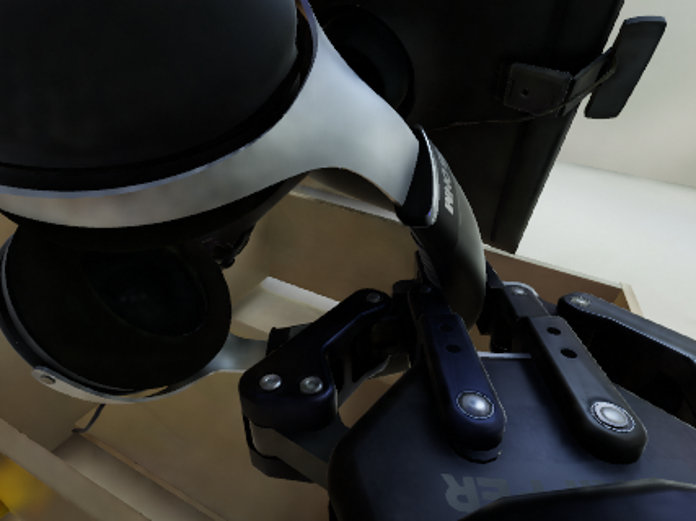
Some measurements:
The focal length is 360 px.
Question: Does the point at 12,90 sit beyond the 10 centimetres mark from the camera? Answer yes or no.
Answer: No

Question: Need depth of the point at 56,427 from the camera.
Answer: Looks like 54.1 centimetres.

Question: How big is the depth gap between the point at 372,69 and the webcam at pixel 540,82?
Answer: Estimated 7.4 centimetres.

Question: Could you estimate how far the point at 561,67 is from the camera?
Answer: 30.8 centimetres from the camera.

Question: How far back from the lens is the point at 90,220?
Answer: 8.1 centimetres.

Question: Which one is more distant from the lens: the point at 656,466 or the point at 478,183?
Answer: The point at 478,183 is the farther one.

